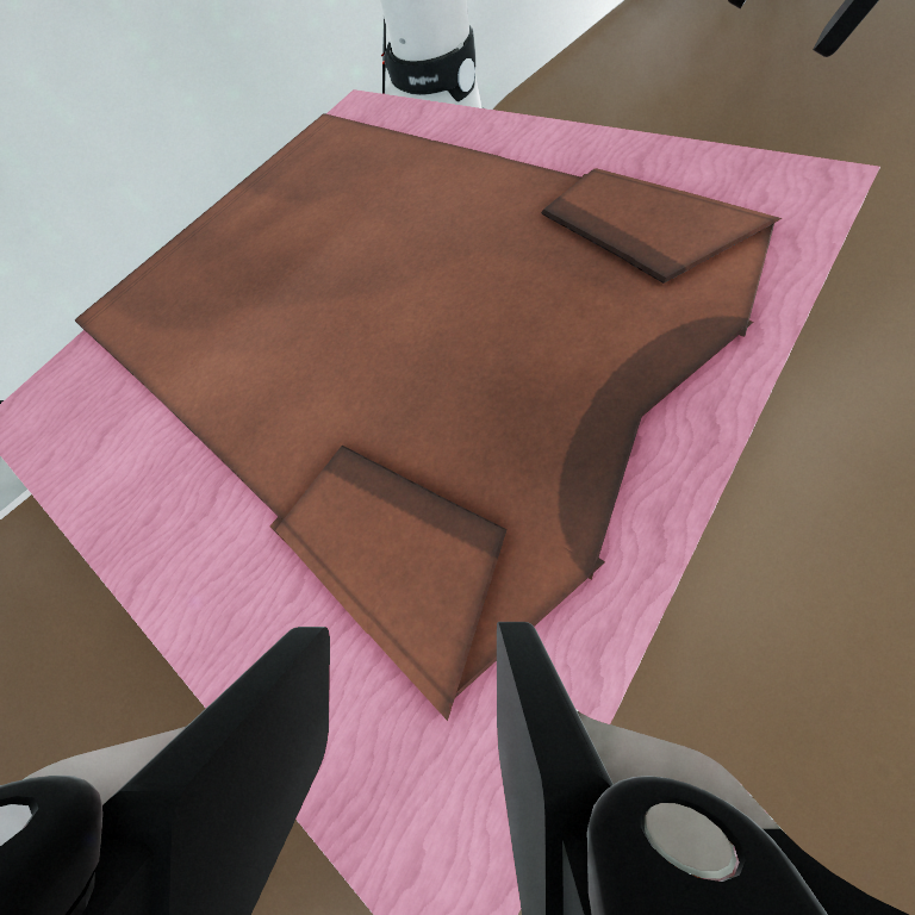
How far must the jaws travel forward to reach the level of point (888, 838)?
0.130 m

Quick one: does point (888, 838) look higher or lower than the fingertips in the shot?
lower

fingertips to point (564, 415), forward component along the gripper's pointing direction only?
0.129 m

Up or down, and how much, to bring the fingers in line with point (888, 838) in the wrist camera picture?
down: 0.144 m

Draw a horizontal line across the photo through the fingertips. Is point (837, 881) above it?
no

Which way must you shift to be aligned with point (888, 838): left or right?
right

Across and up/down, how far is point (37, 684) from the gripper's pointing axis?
left: 0.323 m / down: 0.131 m

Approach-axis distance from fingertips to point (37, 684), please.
0.245 m

